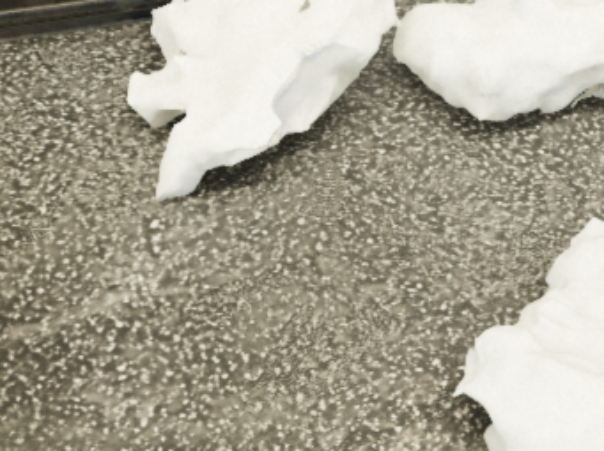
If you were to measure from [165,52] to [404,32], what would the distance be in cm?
12.3

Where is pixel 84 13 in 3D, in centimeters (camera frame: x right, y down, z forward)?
(-11.4, -11.2, 65.7)

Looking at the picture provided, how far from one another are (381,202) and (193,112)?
4.04 inches

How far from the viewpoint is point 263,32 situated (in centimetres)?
58.4

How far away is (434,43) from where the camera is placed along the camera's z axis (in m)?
0.62

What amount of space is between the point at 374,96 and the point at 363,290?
12.8 cm

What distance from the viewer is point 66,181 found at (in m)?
0.60

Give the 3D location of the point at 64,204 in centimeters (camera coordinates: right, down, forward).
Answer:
(-11.2, -1.0, 59.1)

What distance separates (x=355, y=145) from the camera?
62.9 centimetres

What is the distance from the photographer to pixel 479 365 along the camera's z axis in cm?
48.9

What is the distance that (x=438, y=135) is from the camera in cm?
63.8

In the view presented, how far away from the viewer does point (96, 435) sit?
0.52 m

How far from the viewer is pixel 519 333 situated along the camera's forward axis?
481 millimetres

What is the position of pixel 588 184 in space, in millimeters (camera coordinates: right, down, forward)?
(149, -21, 625)

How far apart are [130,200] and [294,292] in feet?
0.31

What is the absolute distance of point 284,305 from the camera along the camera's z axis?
0.56m
